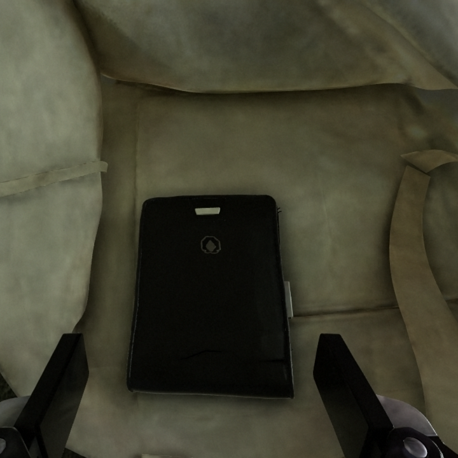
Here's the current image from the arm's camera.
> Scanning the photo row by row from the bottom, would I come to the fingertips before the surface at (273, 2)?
Yes.
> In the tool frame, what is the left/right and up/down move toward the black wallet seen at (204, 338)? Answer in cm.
To center the black wallet seen at (204, 338) on the tool axis, the gripper moves 0.3 centimetres right and 2.4 centimetres down.
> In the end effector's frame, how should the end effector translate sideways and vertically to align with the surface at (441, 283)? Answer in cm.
Aligning the claw with the surface at (441, 283) in the tool frame takes 14.5 centimetres right and 1.6 centimetres down.
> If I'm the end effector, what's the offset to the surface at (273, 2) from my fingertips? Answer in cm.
Shift 4.7 centimetres right, 13.8 centimetres up and 13.5 centimetres forward.
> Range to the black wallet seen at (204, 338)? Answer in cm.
About 16.7 centimetres.
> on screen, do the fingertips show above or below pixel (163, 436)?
The fingertips appear above pixel (163, 436) in the camera image.
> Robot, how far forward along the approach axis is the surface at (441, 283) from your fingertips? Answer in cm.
Estimated 6.0 centimetres.
